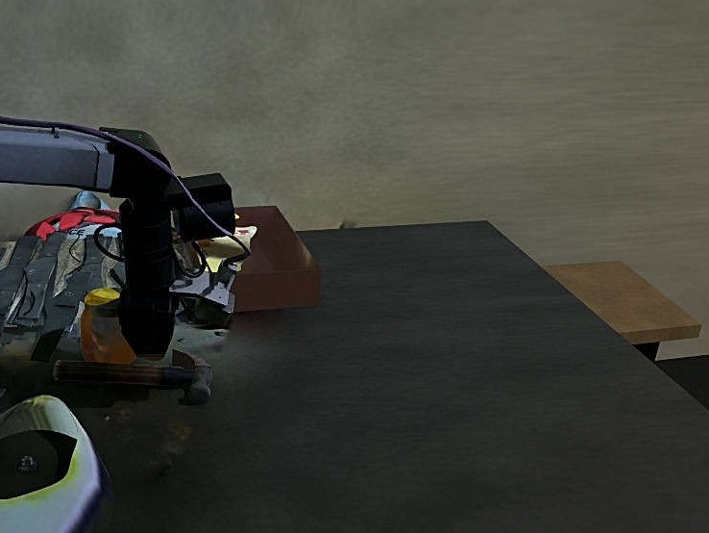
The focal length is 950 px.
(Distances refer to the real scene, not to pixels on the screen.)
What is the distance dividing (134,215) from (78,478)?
11.44 inches

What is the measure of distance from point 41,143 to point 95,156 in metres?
0.06

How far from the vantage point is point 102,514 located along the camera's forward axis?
0.98 metres

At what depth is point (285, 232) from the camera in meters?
1.58

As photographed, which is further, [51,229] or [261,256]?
[51,229]

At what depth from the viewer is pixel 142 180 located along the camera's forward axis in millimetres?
1014

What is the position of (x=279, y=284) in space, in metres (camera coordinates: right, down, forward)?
(-0.113, 0.026, 1.409)

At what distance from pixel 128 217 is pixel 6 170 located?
141 millimetres

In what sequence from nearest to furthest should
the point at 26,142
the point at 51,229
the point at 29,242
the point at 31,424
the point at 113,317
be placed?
1. the point at 26,142
2. the point at 31,424
3. the point at 113,317
4. the point at 29,242
5. the point at 51,229

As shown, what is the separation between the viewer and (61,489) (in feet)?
3.25

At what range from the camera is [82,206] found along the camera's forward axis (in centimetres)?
198.4

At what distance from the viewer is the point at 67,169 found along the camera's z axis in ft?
3.25

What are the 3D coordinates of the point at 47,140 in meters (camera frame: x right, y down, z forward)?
(-0.319, -0.130, 0.976)

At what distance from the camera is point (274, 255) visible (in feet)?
5.20

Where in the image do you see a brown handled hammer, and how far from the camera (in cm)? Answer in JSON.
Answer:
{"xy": [162, 372], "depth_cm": 119.7}

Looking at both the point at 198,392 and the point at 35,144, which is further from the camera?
the point at 198,392

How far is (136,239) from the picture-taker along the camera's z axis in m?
1.06

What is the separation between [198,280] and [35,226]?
85.4 centimetres
